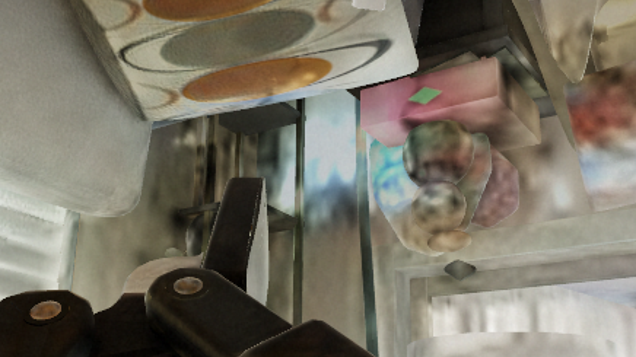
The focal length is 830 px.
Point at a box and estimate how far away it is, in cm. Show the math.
Position in the image: (498, 111)
Edges: (360, 104), (536, 104)
Size in pixels = 536 - 360 = 176 px
Physical size ≈ 35.0 cm
Depth = focal length · physical size / size in pixels = 830 · 35.0 / 176 = 165.1 cm
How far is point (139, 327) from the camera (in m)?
0.12
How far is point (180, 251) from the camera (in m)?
1.87
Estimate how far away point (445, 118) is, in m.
1.57
